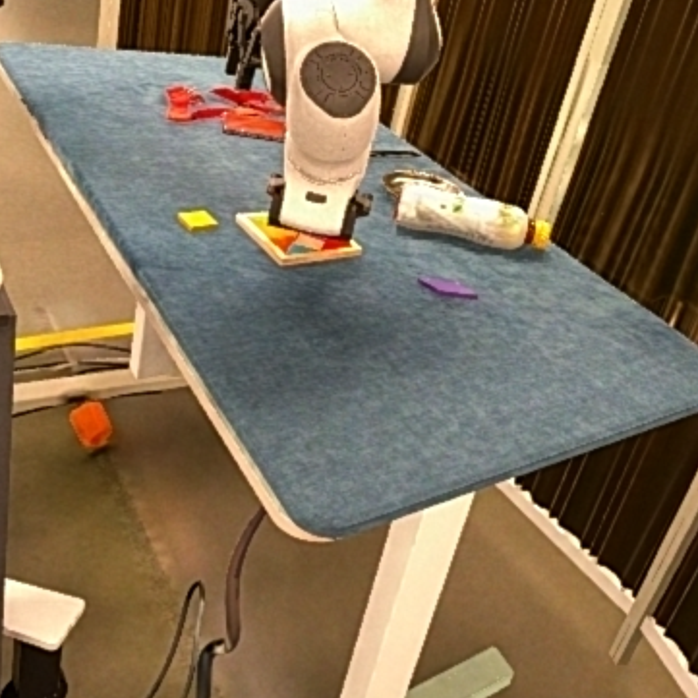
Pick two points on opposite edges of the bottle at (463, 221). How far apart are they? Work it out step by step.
Real size ≈ 5.8 cm
Edge pixels: (460, 237), (469, 197)
Size in the image = √((469 - 460)² + (237 - 197)²) = 41 px
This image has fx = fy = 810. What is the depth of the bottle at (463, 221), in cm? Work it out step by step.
Distance from the camera = focal length · real size / size in the image = 810 · 5.8 / 41 = 114.6 cm
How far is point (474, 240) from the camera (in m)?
1.14
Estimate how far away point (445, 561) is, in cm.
103.7
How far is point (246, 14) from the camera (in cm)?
102.9
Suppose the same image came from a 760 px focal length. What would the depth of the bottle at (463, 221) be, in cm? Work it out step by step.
Distance from the camera = focal length · real size / size in the image = 760 · 5.8 / 41 = 107.5 cm
